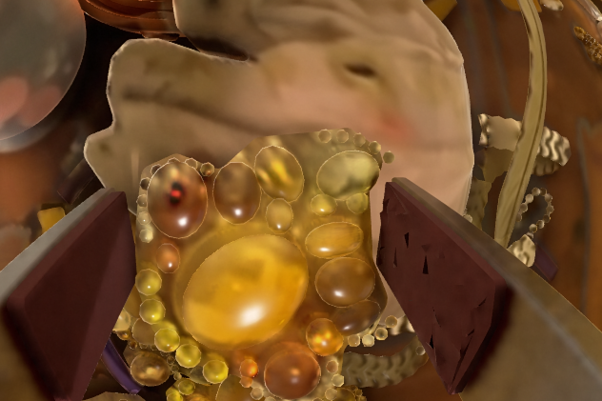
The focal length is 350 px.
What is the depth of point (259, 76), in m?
0.097
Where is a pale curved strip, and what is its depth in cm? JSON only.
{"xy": [524, 150], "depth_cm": 11.1}
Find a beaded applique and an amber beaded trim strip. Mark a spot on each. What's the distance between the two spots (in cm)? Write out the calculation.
Beaded applique: at (270, 310), depth ≈ 7.5 cm
Amber beaded trim strip: at (599, 53), depth ≈ 11.7 cm
Difference in the image plane ≈ 24.0 cm
Depth difference = 11.7 - 7.5 = 4.2 cm
Total distance = √(difference in the image plane² + depth difference²) = √(24.0² + 4.2²) = 24.4 cm
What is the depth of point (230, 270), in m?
0.072
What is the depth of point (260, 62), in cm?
9.8
